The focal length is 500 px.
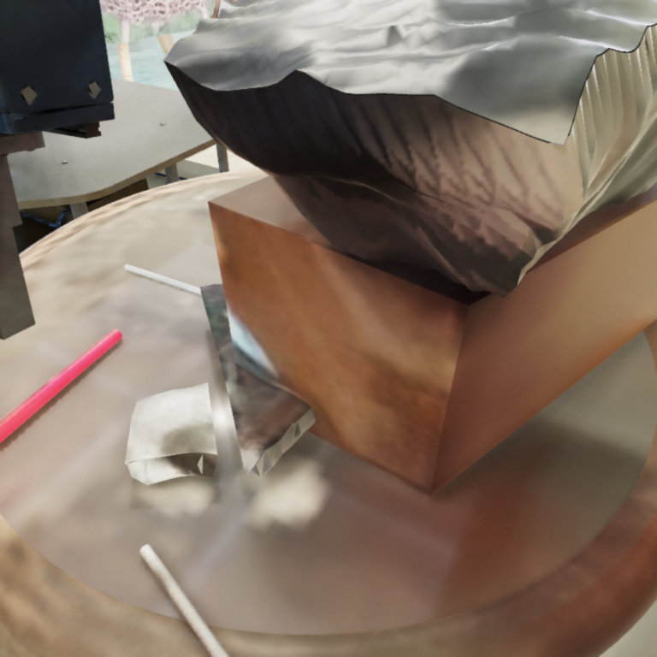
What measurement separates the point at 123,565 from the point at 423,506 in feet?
0.46

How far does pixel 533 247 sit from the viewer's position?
5.40 inches

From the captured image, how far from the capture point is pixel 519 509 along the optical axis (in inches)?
9.66

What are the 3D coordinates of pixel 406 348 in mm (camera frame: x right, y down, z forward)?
(31, 8, 198)

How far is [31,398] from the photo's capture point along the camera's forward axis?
28.5cm

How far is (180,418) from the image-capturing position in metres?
0.26

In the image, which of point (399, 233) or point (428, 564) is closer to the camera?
point (399, 233)

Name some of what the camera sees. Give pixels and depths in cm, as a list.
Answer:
- thin red rod (14, 422): 27.4 cm
- small white wrapper (180, 443): 24.8 cm
- thin white stick (169, 580): 21.3 cm

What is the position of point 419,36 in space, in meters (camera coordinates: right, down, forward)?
(0.026, -0.084, 0.145)

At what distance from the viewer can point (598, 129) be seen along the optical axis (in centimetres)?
11.9

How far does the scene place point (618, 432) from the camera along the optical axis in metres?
0.28

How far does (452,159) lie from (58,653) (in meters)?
0.23

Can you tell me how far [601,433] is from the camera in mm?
282

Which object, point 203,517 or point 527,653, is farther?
point 203,517

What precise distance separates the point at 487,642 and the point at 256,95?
0.22 metres

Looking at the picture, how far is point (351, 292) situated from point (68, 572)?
173 millimetres

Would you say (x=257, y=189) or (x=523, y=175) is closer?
(x=523, y=175)

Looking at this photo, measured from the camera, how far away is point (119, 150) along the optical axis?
750mm
